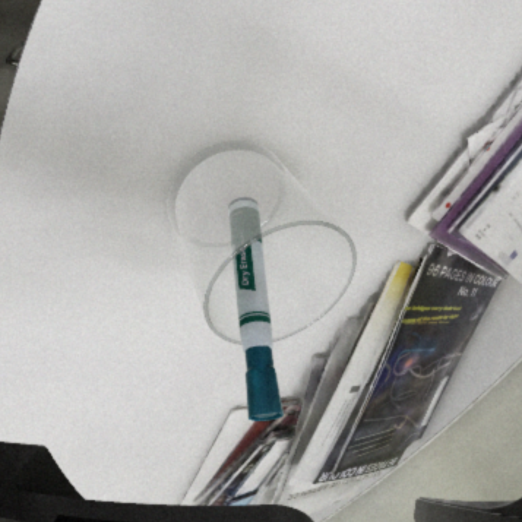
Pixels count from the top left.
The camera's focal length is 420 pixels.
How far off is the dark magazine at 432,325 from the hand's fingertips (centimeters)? 35.0
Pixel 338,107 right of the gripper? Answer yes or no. Yes
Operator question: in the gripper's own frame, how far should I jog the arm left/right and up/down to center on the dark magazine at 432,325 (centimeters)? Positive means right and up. [15.1, -5.1]
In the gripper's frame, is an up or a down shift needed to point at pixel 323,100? up
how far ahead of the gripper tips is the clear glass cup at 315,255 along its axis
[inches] 5.1
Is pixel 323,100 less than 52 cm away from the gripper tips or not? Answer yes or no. Yes
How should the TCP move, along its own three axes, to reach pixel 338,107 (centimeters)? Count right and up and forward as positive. [2.0, 16.2, 15.8]
